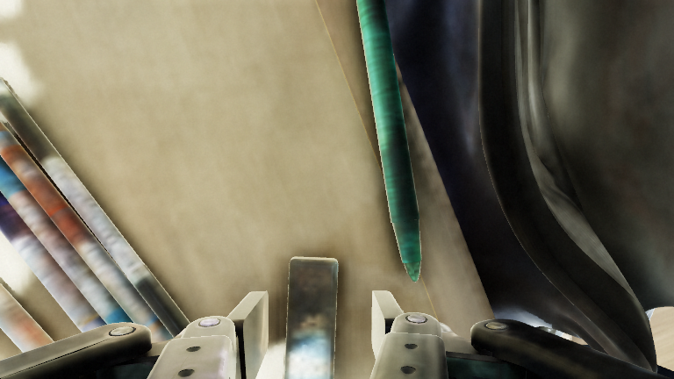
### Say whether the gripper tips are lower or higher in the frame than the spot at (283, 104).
Lower.

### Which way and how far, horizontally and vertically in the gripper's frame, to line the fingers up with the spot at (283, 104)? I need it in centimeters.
1.6 centimeters left / 8.4 centimeters up.

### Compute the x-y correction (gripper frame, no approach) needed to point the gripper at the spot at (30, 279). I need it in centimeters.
12.0 centimeters left / 1.1 centimeters up.

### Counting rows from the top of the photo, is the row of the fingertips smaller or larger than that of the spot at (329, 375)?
Smaller.

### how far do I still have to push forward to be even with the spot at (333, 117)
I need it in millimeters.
12 millimeters.

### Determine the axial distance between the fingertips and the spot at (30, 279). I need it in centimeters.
1.2 centimeters.

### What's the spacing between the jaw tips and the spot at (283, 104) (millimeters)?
86 millimeters.

